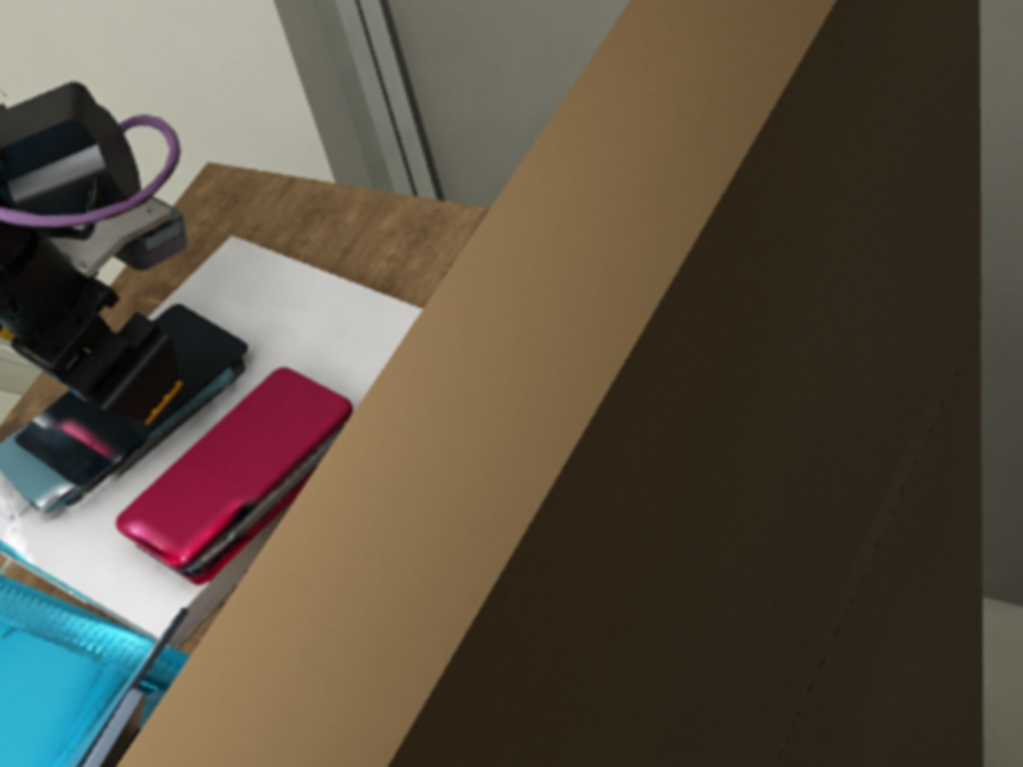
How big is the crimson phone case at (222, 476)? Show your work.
True span ≈ 15.4 cm
Endpoints: (147, 549), (319, 384)
Apparent span = √((319 - 147)² + (549 - 384)²) = 238 px
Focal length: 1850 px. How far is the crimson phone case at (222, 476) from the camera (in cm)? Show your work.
Distance = focal length × true span / apparent span = 1850 × 15.4 / 238 = 119.7 cm
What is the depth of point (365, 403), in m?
0.709
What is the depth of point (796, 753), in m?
1.022
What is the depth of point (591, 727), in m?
0.747
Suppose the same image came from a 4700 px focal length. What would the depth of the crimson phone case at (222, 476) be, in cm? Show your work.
Distance = focal length × true span / apparent span = 4700 × 15.4 / 238 = 304.1 cm
